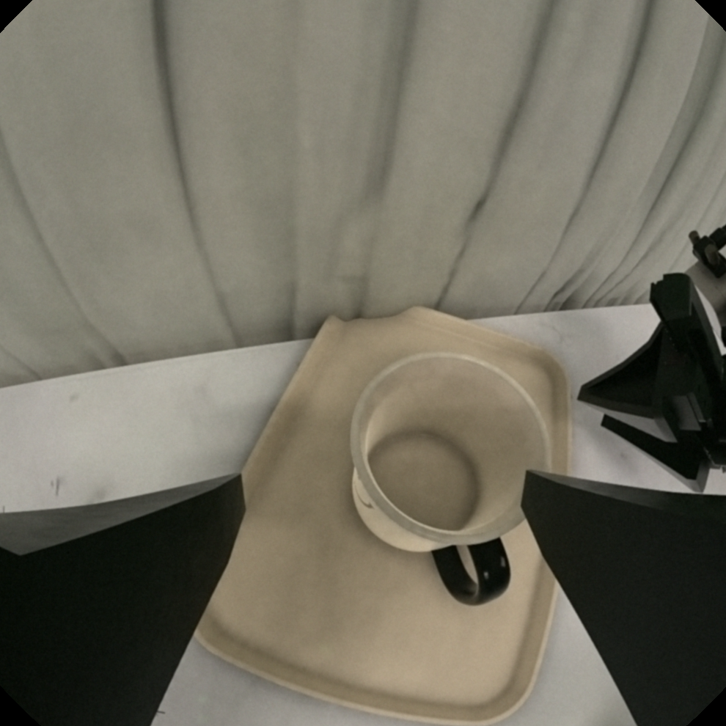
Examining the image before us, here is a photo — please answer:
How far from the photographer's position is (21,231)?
0.110m

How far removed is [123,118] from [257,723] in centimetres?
29.4

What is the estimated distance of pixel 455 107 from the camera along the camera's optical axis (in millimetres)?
130

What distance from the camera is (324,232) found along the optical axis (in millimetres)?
180

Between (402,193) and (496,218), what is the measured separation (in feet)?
0.229

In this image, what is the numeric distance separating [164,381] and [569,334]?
33.2 centimetres

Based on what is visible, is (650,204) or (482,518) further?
(650,204)

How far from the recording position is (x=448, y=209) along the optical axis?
0.183 metres

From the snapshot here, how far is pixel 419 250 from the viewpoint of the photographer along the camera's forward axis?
206mm

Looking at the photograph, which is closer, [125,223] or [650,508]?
[650,508]

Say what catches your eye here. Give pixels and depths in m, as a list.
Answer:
- cream mug (470, 430): 0.169 m

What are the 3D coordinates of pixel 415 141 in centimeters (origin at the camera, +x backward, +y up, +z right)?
(-14.4, 11.2, 2.7)

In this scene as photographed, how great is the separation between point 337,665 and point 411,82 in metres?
0.280

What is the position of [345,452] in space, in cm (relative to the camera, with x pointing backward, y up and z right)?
(-18.7, -5.1, -1.0)

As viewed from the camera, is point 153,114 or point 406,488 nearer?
point 153,114

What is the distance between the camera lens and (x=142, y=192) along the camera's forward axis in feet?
0.421

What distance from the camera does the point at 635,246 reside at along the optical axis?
24.0cm

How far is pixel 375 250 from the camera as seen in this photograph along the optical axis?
0.655ft
